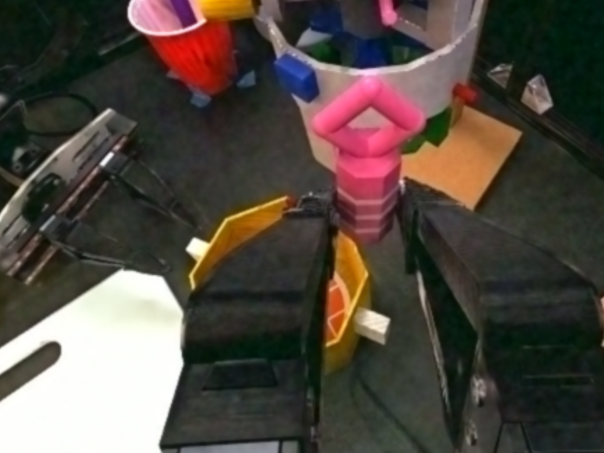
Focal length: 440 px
closest between the pink striped cylinder located at (363, 167) and the spot at pixel (421, 75)	the pink striped cylinder located at (363, 167)
est. distance the spot at pixel (347, 403) to the pink striped cylinder located at (363, 167)	29.3 cm
the spot at pixel (486, 147) camera distance	42.5 cm
